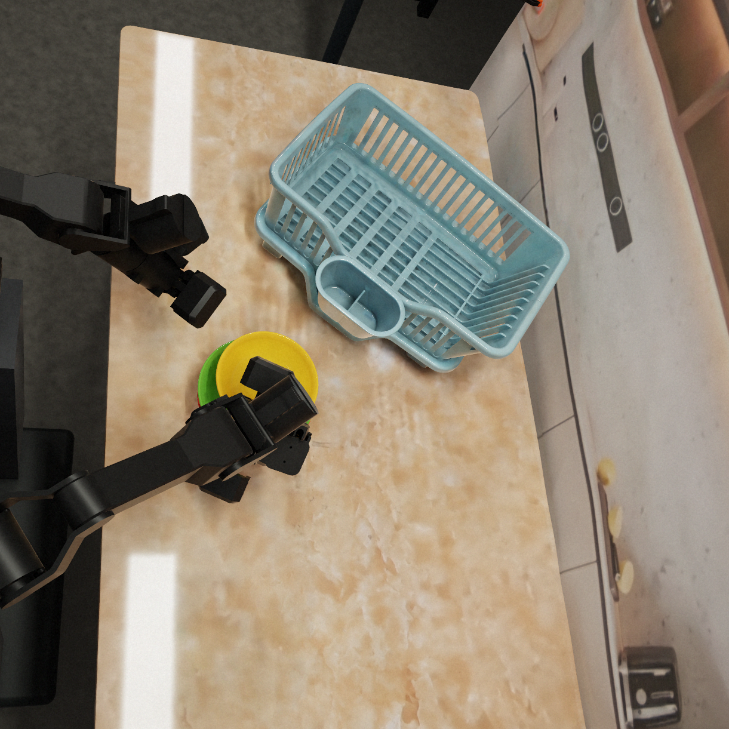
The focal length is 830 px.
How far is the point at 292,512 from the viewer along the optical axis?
1211 millimetres

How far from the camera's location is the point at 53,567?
715mm

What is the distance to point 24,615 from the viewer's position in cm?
157.6

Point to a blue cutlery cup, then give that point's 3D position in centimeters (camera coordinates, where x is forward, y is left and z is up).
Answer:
(348, 314), at (120.6, 2.3, 7.3)

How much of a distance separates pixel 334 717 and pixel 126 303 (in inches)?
26.12

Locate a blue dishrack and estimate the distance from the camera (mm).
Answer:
(412, 237), 1416 mm

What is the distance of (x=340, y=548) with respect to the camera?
1216mm

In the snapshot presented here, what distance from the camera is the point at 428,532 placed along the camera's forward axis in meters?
1.28

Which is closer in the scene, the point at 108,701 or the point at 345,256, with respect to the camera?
the point at 108,701

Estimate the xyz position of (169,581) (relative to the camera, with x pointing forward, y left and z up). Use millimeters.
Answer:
(1114, 262, -291)

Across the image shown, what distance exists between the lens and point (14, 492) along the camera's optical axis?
0.72 metres

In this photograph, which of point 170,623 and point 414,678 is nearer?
point 170,623

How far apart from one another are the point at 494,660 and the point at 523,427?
385mm

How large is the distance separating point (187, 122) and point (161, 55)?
0.14 m

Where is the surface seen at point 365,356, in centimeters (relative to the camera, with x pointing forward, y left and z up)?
(135.5, -0.1, 1.4)

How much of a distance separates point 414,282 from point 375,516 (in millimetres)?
402

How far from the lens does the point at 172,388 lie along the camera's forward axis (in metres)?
1.22

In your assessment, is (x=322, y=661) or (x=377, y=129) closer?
(x=322, y=661)

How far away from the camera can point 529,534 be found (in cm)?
133.5
